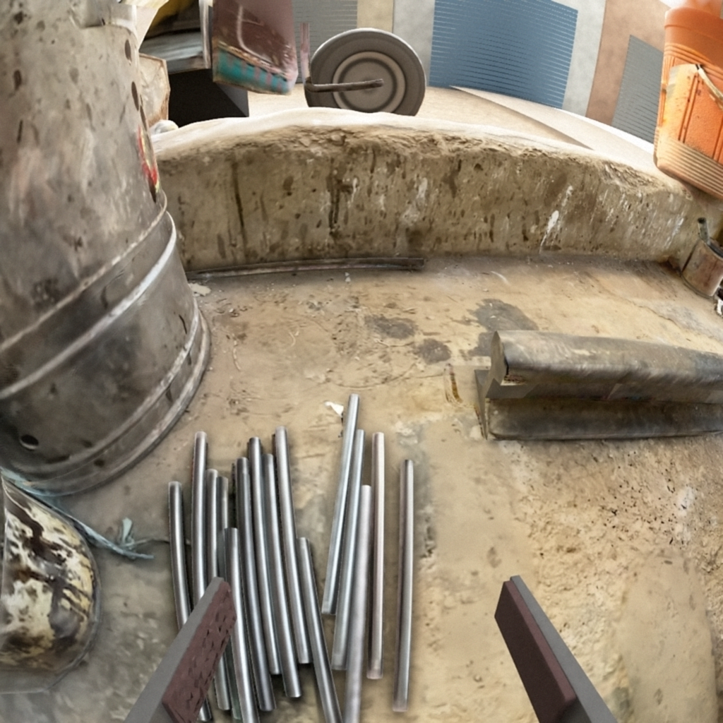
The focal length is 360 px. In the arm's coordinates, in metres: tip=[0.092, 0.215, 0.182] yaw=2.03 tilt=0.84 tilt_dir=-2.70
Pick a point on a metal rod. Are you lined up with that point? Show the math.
Metal rod: pixel (282, 466)
Going straight down, the gripper lands at: (358, 617)
Gap right in the image ~ -0.074 m
Gap up in the image ~ 0.138 m
Image right, in the arm's axes = (cos(yaw), sin(yaw)) = (cos(2.03), sin(2.03)) = (-0.443, 0.896)
Image up, in the arm's axes = (-sin(yaw), cos(yaw)) = (-0.896, -0.443)
Move = gap right * image right + gap up * image up = -0.074 * (-0.443, 0.896) + 0.138 * (-0.896, -0.443) = (-0.091, -0.127) m
New position = tip + move = (0.092, 0.215) + (-0.091, -0.127) = (0.001, 0.088) m
Distance to move = sqrt((-0.091)**2 + (-0.127)**2) = 0.156 m
Lined up (within 0.02 m)? 0.156 >= 0.02, so no
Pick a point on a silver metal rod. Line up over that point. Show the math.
Silver metal rod: pixel (399, 692)
Going straight down, the gripper lands at: (358, 617)
Gap right in the image ~ 0.032 m
Gap up in the image ~ -0.067 m
Image right, in the arm's axes = (cos(yaw), sin(yaw)) = (cos(2.03), sin(2.03)) = (-0.443, 0.896)
Image up, in the arm's axes = (-sin(yaw), cos(yaw)) = (-0.896, -0.443)
Move = gap right * image right + gap up * image up = 0.032 * (-0.443, 0.896) + (-0.067) * (-0.896, -0.443) = (0.046, 0.058) m
New position = tip + move = (0.092, 0.215) + (0.046, 0.058) = (0.138, 0.273) m
Distance to move = sqrt(0.046**2 + 0.058**2) = 0.074 m
Lined up already (within 0.02 m)? 0.074 >= 0.02, so no
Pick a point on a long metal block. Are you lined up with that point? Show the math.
Long metal block: pixel (532, 392)
Going straight down, the gripper lands at: (358, 617)
Gap right in the image ~ 0.193 m
Gap up in the image ~ 0.217 m
Image right, in the arm's axes = (cos(yaw), sin(yaw)) = (cos(2.03), sin(2.03)) = (-0.443, 0.896)
Image up, in the arm's axes = (-sin(yaw), cos(yaw)) = (-0.896, -0.443)
Move = gap right * image right + gap up * image up = 0.193 * (-0.443, 0.896) + 0.217 * (-0.896, -0.443) = (-0.280, 0.077) m
New position = tip + move = (0.092, 0.215) + (-0.280, 0.077) = (-0.188, 0.292) m
Distance to move = sqrt((-0.280)**2 + 0.077**2) = 0.290 m
Lined up (within 0.02 m)? 0.290 >= 0.02, so no
